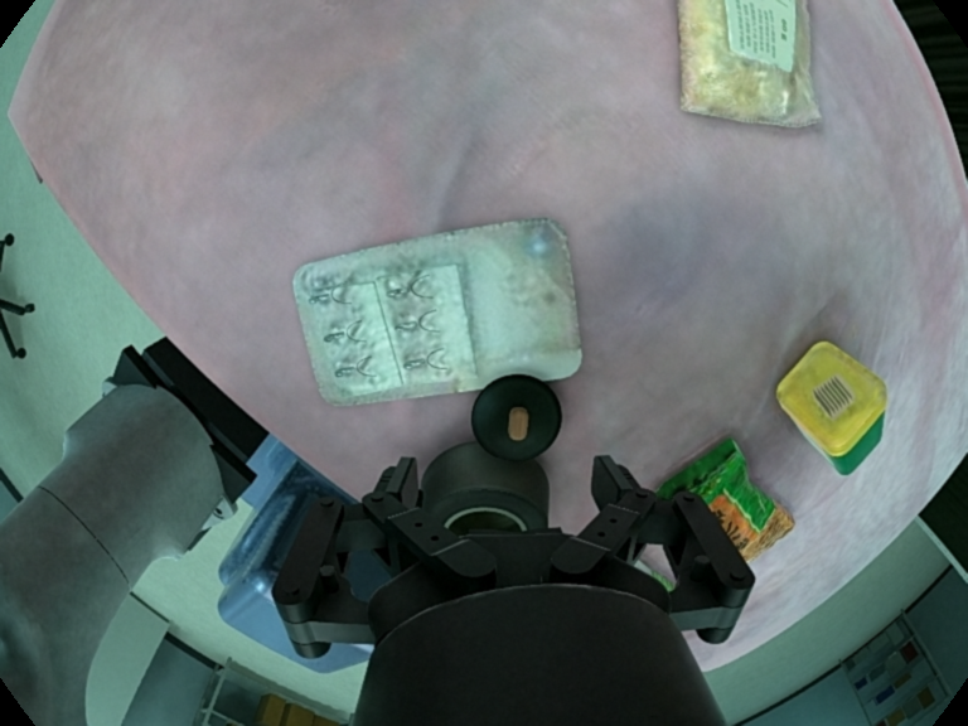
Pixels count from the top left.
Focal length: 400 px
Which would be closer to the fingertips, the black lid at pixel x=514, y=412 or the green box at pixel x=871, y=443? the black lid
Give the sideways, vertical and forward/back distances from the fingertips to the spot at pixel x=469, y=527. left 23 mm, down 107 mm, forward 103 mm
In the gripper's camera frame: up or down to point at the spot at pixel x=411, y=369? up
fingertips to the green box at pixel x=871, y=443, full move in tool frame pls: right 299 mm, down 14 mm, forward 12 mm
